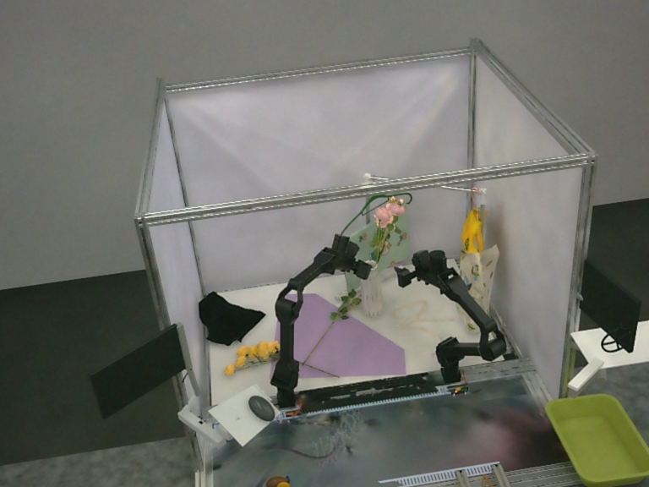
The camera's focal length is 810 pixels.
Q1. Estimate how far from the lens the white ribbed vase near (372, 309) is.
1. 5.5 m
2. 3.3 m
3. 2.0 m
A1. 2

Q2. Less than 6 m between the lens and the spot at pixel (288, 162)?
1. Yes
2. No
A2. 1

Q3. Say which is nearer to the lens: the computer mouse near (264, 413) or the spot at pixel (378, 280).
1. the computer mouse near (264, 413)
2. the spot at pixel (378, 280)
A3. 1

Q4. farther from camera: the spot at pixel (324, 283) or the yellow-green basin near (591, 425)?
1. the spot at pixel (324, 283)
2. the yellow-green basin near (591, 425)
A4. 1

Q5. Nearer to camera: the spot at pixel (202, 83), or the spot at pixel (584, 456)?
1. the spot at pixel (202, 83)
2. the spot at pixel (584, 456)
A5. 2

Q6. Please report the distance between the lens and the spot at pixel (345, 203).
1. 3.5 m
2. 1.6 m
A6. 1

